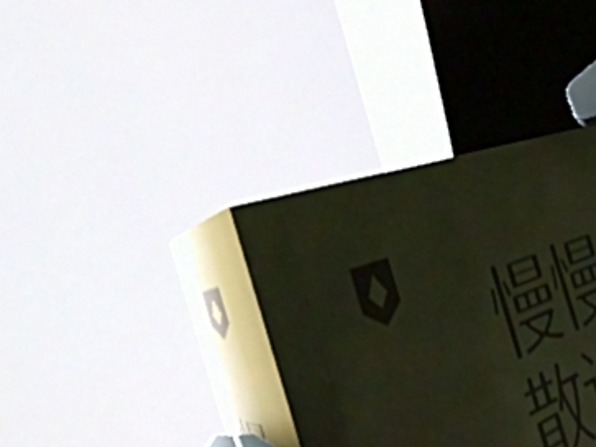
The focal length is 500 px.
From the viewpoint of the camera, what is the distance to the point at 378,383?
0.10 metres

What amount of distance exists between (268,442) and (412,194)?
59mm

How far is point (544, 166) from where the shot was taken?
0.469 feet

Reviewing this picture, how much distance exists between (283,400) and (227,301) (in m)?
0.02

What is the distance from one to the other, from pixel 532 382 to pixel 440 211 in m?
0.04

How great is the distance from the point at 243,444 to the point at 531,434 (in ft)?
0.22

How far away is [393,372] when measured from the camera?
0.10 meters

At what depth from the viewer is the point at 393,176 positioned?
4.48 inches

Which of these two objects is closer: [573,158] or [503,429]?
[503,429]

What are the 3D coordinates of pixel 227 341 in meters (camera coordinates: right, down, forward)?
(-0.015, 0.024, 0.098)

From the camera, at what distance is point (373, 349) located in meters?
0.10

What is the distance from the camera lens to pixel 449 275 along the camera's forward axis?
11.6 centimetres

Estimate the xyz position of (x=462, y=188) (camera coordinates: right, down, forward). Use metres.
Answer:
(0.034, -0.006, 0.125)

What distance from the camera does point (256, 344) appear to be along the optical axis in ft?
0.30

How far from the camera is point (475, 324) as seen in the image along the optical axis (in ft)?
0.38

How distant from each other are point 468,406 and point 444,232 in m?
0.04

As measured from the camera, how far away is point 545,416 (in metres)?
0.12

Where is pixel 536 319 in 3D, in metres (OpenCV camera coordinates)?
(0.052, 0.023, 0.128)
